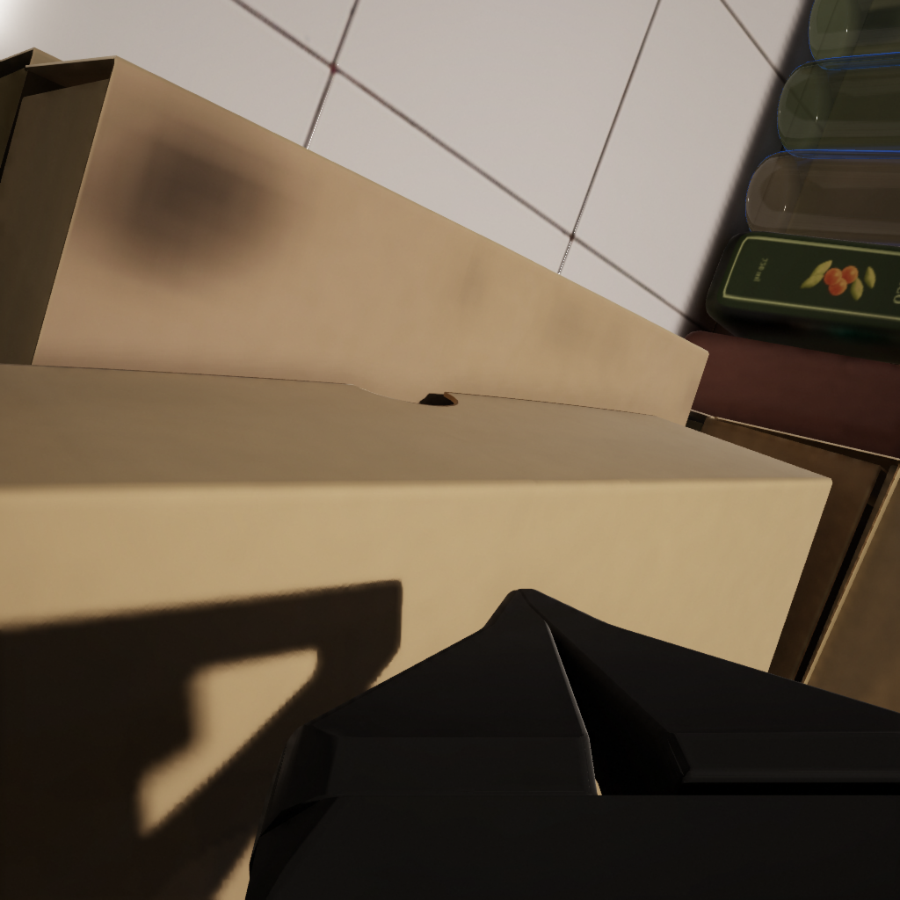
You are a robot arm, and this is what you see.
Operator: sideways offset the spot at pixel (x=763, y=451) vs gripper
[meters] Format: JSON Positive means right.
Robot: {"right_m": 0.101}
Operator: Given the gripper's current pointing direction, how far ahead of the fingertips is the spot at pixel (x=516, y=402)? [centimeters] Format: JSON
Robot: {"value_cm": 11.2}
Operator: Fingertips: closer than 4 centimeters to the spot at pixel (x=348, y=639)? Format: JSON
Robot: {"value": true}
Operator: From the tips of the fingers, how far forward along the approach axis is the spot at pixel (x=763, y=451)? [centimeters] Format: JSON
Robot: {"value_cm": 17.1}
